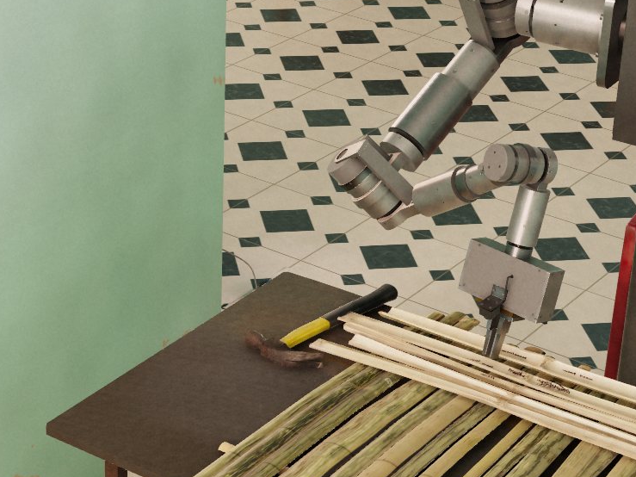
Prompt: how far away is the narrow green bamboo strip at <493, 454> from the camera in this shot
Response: 8.4 feet

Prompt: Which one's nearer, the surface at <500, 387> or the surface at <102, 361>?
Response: the surface at <500, 387>

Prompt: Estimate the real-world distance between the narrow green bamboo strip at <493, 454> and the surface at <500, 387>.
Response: 0.6 feet

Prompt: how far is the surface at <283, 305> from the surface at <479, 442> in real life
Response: 1.6 feet

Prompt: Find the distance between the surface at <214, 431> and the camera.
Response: 8.6 feet

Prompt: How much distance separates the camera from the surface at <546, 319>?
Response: 8.9 feet

